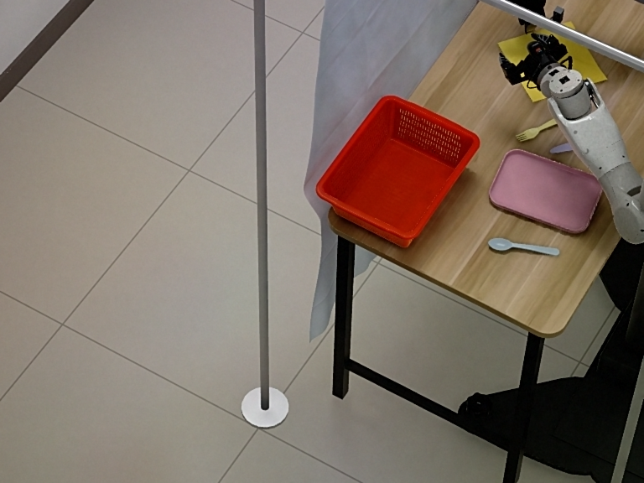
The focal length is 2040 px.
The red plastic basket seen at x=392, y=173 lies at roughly four hundred sixty-five centimetres from the camera.
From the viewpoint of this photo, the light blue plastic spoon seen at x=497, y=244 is four hundred fifty-four centimetres away.
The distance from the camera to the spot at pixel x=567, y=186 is four hundred sixty-four centimetres.
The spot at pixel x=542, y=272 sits four hundred fifty centimetres from the camera.
